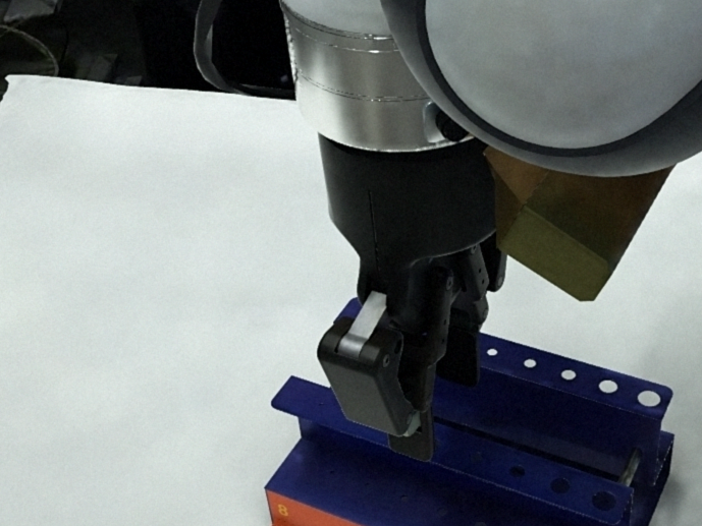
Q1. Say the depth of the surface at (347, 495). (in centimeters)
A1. The camera is 59.1 cm from the surface at (347, 495).

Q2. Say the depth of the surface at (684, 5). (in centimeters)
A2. The camera is 22.7 cm from the surface at (684, 5).

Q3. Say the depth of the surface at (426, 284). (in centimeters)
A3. The camera is 45.4 cm from the surface at (426, 284).

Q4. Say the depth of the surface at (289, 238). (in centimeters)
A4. The camera is 80.3 cm from the surface at (289, 238).

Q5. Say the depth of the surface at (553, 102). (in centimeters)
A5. The camera is 24.7 cm from the surface at (553, 102).

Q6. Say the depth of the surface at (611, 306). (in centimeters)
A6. The camera is 73.0 cm from the surface at (611, 306).

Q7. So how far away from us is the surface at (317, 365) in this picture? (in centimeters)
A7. Close to 71.4 cm.

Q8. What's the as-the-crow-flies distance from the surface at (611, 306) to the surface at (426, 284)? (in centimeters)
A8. Roughly 31.1 cm in a straight line.

